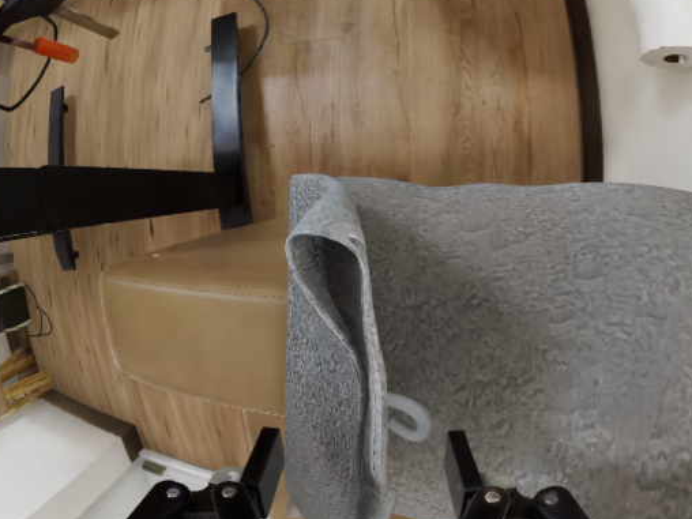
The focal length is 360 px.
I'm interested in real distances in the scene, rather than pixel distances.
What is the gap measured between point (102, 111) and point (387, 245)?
127.0 cm

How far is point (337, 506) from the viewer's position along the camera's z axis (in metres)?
0.160

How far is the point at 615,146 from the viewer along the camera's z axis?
62.2cm

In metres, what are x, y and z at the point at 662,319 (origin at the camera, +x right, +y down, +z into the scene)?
(0.177, 0.042, 0.149)

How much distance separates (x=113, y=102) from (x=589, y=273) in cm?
133.5

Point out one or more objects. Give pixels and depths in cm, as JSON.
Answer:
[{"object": "toilet paper roll", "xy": [666, 25], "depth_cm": 26.8}]

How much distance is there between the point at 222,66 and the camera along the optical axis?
81.3 cm

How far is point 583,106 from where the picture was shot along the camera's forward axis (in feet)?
2.420

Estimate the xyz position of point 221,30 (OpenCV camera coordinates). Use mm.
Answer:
(-350, -598, 799)

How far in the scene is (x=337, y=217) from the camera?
0.103 m

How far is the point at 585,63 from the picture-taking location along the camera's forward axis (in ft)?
2.237

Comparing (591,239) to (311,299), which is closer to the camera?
(311,299)

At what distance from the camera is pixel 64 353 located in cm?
124.6

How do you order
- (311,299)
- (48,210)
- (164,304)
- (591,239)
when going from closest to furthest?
1. (311,299)
2. (591,239)
3. (164,304)
4. (48,210)

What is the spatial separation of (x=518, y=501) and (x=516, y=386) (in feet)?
0.421

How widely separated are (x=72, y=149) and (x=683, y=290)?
1.559m

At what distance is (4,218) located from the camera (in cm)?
27.1

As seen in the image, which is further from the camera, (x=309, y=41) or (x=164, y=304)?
(x=309, y=41)
